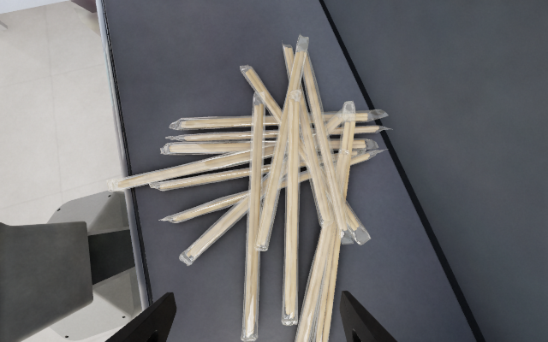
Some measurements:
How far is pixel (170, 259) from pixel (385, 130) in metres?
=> Approx. 0.29 m.
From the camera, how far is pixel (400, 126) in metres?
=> Approx. 0.20 m.
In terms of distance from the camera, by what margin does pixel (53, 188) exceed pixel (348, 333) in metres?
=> Approx. 0.94 m.
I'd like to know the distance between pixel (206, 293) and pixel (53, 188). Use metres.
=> Approx. 1.47 m.
